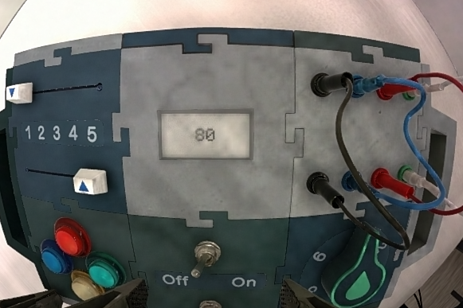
<question>how far from point (87, 149) are the gripper tips right now
Use a full sentence.</question>
<answer>The distance separating point (87, 149) from the fingertips is 0.110 m.</answer>
<question>Along the gripper's forward direction, how far do the fingertips have left to point (10, 223)? Use a full sentence.</question>
<answer>The gripper's remaining advance to be level with point (10, 223) is 0.044 m.</answer>
<question>Left/right offset of point (10, 223) with respect to the end effector? Use a full sentence.</question>
<answer>The side offset from the fingertips to point (10, 223) works out to 0.189 m to the left.</answer>
